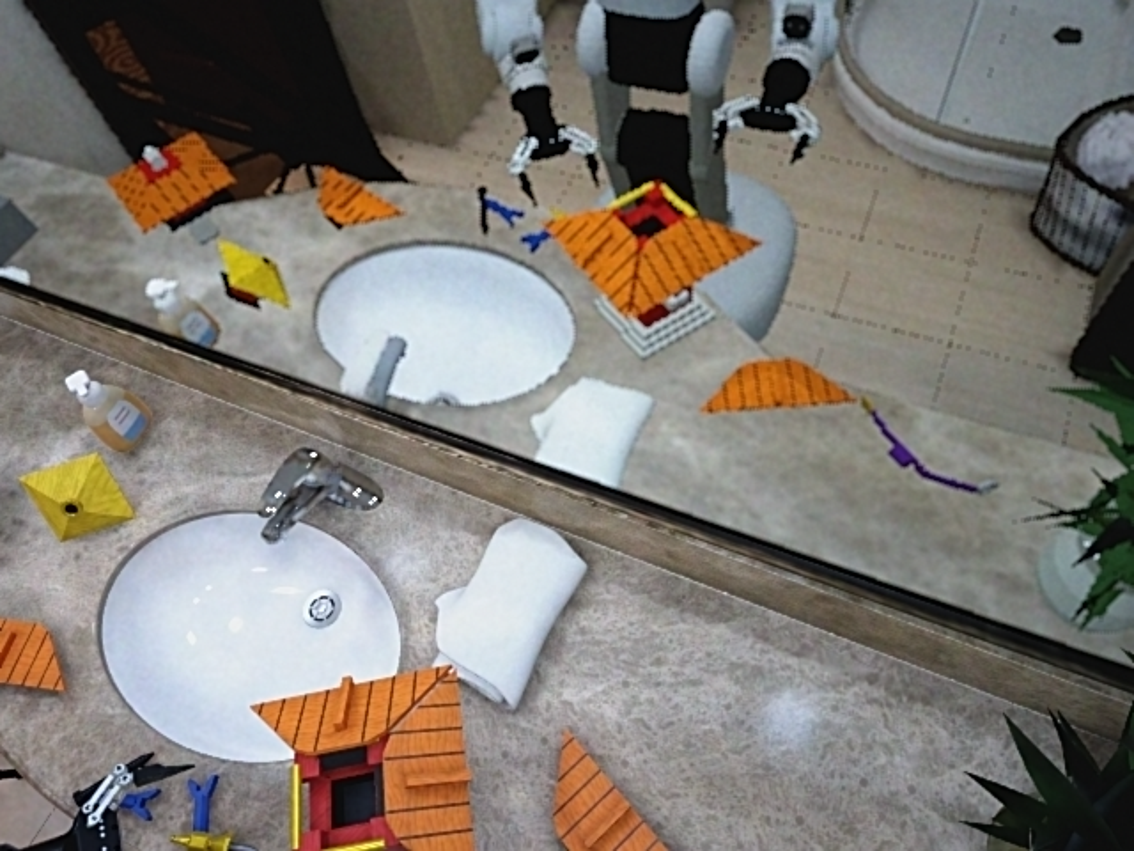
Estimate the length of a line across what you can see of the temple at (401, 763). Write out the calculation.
Physical size: about 17.2 cm
Edge pixels: (290, 776), (465, 757)
Apparent size = sqrt((465 - 290)^2 + (776 - 757)^2) = 176 px
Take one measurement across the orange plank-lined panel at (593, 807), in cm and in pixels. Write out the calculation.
Physical size: about 8.1 cm
Edge pixels: (559, 837), (616, 789)
Apparent size = sqrt((616 - 559)^2 + (837 - 789)^2) = 75 px
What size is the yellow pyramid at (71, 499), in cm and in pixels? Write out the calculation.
Physical size: about 11.7 cm
Edge pixels: (39, 510), (118, 484)
Apparent size = sqrt((118 - 39)^2 + (510 - 484)^2) = 83 px
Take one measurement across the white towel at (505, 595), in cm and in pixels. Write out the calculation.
Physical size: about 22.2 cm
Edge pixels: (462, 680), (542, 525)
Apparent size = sqrt((542 - 462)^2 + (680 - 525)^2) = 174 px
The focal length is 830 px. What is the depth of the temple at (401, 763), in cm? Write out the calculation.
Depth = focal length * physical size / apparent size = 830 * 17.2 / 176 = 81.1 cm
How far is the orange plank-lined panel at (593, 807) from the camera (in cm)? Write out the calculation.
Depth = focal length * physical size / apparent size = 830 * 8.1 / 75 = 89.6 cm
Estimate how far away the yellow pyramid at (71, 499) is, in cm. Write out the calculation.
Depth = focal length * physical size / apparent size = 830 * 11.7 / 83 = 117.0 cm
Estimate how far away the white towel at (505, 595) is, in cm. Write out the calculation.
Depth = focal length * physical size / apparent size = 830 * 22.2 / 174 = 105.9 cm
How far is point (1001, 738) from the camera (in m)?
0.96
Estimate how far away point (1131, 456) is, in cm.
55.5
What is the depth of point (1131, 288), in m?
0.45
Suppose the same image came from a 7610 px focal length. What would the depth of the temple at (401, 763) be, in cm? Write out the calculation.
Depth = focal length * physical size / apparent size = 7610 * 17.2 / 176 = 743.7 cm
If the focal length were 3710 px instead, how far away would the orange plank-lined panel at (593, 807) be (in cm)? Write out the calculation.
Depth = focal length * physical size / apparent size = 3710 * 8.1 / 75 = 400.7 cm
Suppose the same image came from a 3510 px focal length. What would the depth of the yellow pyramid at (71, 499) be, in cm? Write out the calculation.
Depth = focal length * physical size / apparent size = 3510 * 11.7 / 83 = 494.8 cm
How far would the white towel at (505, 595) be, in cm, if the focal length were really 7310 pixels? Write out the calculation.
Depth = focal length * physical size / apparent size = 7310 * 22.2 / 174 = 932.7 cm
